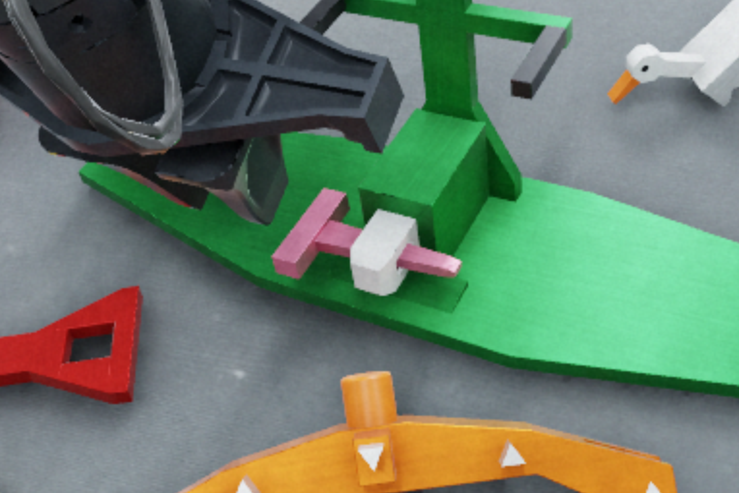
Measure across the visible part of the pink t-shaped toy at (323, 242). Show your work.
Real span ≈ 2.4 cm
Opposite edges: (297, 222), (340, 255)
Span in pixels = √((340 − 297)² + (255 − 222)²) = 54 px
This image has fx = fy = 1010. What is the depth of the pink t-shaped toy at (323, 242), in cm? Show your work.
Depth = focal length × real span ÷ span in pixels = 1010 × 2.4 ÷ 54 = 44.9 cm
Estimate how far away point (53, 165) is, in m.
0.562
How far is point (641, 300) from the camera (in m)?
0.411
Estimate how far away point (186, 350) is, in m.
0.444
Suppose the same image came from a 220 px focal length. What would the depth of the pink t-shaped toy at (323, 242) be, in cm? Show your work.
Depth = focal length × real span ÷ span in pixels = 220 × 2.4 ÷ 54 = 9.8 cm
